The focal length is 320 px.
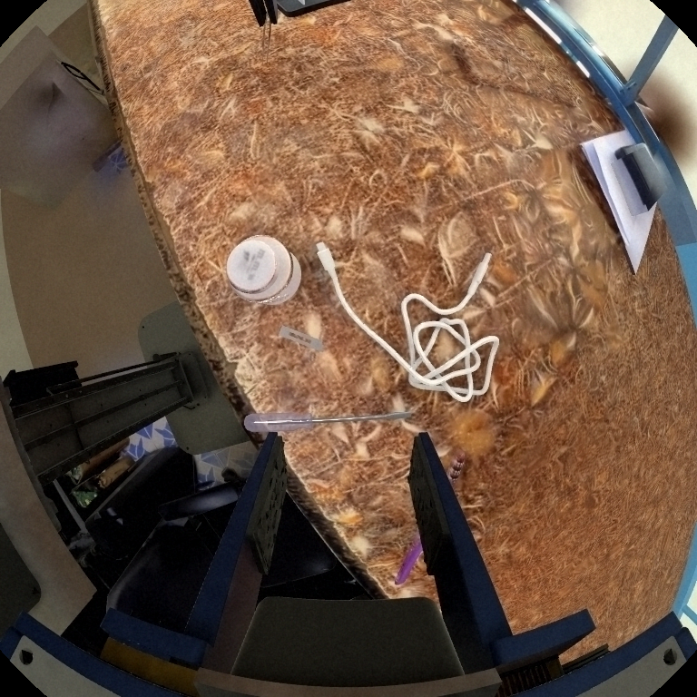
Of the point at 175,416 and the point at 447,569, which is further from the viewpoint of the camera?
the point at 175,416

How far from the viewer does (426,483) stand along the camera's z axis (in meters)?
0.099

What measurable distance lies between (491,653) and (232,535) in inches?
2.80

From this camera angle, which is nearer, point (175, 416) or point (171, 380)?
point (171, 380)

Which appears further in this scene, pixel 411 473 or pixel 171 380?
pixel 171 380

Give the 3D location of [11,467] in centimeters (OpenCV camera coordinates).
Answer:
(-27.3, 9.7, 13.8)

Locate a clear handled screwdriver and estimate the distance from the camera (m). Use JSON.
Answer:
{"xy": [274, 424], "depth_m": 0.266}

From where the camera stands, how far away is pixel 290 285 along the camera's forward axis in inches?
10.54

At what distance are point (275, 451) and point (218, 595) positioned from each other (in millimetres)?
61

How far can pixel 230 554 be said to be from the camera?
6.7 cm

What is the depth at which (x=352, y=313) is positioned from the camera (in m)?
0.268

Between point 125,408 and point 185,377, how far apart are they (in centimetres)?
27.8

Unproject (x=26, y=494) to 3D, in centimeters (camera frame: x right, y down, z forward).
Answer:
(-26.5, 12.0, 14.4)

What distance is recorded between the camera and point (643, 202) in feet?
0.760

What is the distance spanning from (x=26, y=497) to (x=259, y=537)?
0.254m

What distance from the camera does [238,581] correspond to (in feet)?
0.210

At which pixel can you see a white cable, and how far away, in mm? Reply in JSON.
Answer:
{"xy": [327, 263], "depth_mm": 251}

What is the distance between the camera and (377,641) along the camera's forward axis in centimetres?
2.4

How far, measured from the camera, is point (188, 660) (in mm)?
34

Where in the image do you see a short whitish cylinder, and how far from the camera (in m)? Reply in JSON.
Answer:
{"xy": [256, 268], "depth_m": 0.216}

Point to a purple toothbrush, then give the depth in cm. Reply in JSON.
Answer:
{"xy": [411, 558], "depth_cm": 28.8}
